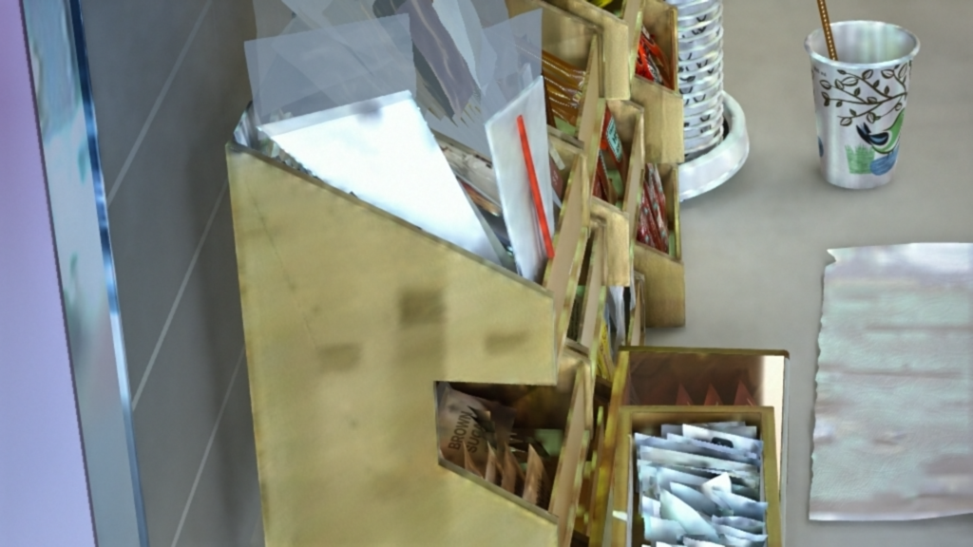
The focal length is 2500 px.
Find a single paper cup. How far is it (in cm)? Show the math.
Position in the image: (860, 121)
Opposite edges: (834, 184), (866, 21)
Size in pixels = sqrt((866 - 834)^2 + (184 - 21)^2) = 166 px
Physical size ≈ 13.3 cm
Distance = focal length * physical size / size in pixels = 2500 * 13.3 / 166 = 200.3 cm
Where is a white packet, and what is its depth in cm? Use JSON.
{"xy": [512, 167], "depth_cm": 120.1}
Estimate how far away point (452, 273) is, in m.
1.204
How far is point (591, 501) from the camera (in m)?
1.523
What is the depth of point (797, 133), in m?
2.078
